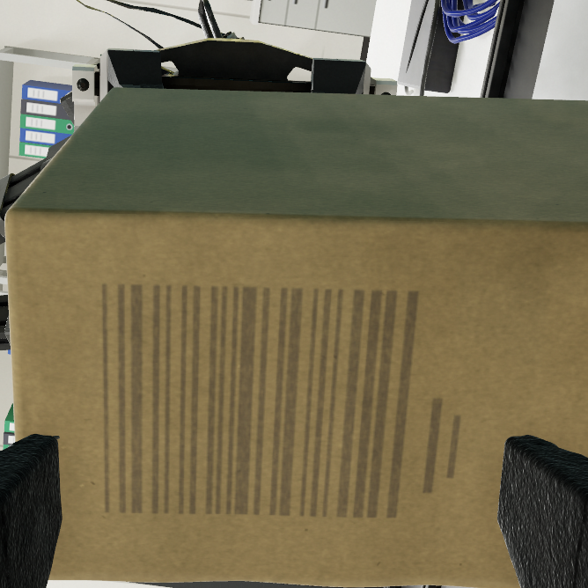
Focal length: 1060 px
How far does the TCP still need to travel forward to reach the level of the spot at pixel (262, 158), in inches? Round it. 4in
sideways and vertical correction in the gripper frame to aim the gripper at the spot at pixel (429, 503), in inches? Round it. right: 1in, then down: 1in
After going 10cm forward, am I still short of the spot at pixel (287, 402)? no
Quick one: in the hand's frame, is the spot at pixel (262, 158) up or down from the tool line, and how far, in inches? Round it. up: 1in
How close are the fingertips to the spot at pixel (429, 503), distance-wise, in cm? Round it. 7cm
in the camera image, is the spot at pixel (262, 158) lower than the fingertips no
